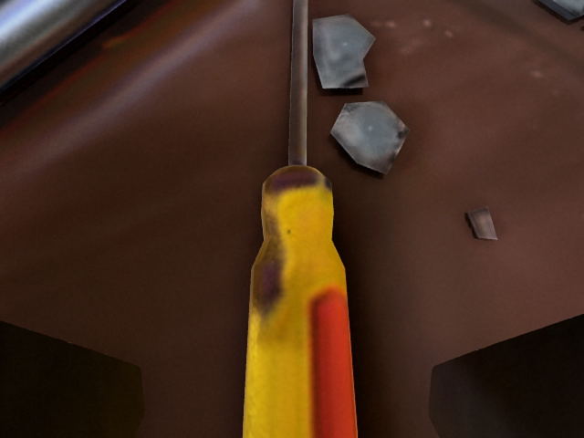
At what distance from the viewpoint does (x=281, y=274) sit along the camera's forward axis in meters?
0.09

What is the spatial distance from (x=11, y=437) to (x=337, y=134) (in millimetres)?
112

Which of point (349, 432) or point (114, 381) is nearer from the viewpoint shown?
point (114, 381)

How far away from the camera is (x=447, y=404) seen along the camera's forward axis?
0.06 metres

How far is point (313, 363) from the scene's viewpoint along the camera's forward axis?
0.08 meters

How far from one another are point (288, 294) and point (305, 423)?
0.094 feet

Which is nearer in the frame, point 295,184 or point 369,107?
point 295,184

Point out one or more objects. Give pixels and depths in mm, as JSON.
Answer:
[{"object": "yellow orange handled screwdriver", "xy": [291, 385], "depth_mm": 78}, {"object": "gray shard", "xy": [329, 40], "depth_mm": 133}]

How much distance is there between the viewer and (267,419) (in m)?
0.08

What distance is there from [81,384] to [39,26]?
5.36 inches

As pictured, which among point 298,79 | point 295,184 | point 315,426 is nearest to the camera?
point 315,426

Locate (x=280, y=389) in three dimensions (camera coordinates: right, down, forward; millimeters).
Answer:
(-3, 40, 78)

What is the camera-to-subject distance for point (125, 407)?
62 mm

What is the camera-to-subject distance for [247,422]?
81 millimetres

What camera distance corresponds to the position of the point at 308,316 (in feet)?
0.27

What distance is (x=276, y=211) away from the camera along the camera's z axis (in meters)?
0.10

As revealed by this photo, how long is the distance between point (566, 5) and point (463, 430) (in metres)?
0.17

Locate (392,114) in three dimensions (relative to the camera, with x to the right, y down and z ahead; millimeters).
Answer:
(37, -39, 124)
